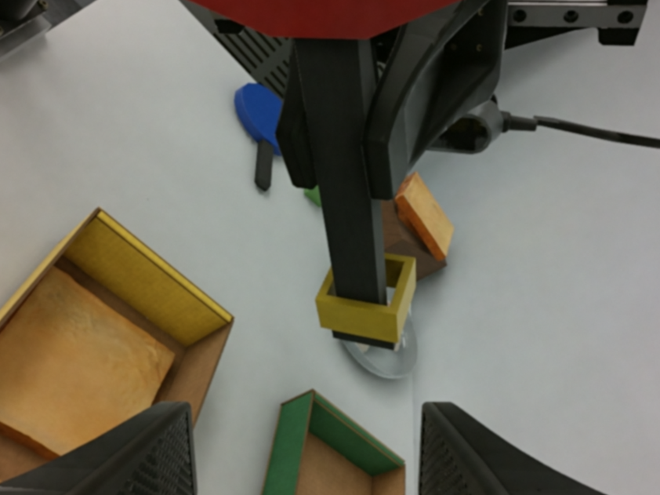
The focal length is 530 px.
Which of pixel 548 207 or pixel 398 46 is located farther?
pixel 548 207

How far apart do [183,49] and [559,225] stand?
1.855 feet

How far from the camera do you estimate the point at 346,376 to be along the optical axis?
2.064ft

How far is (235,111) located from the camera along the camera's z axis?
72.1 centimetres

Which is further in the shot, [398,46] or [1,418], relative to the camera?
[1,418]

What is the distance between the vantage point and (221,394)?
471mm

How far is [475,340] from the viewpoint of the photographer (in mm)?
714

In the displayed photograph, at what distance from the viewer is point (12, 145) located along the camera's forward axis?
1.407 feet

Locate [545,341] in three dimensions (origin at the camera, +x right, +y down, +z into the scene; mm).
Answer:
(261, 114, 634)

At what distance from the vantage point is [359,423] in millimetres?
605

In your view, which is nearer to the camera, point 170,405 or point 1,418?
point 170,405

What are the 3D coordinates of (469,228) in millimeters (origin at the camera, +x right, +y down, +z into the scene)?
(235, -31, 883)

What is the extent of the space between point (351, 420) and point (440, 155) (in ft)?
2.396

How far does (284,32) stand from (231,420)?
1.353 ft

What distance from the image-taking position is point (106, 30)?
23.21 inches

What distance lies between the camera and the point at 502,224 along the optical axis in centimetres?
83.1

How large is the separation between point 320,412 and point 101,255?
9.70 inches
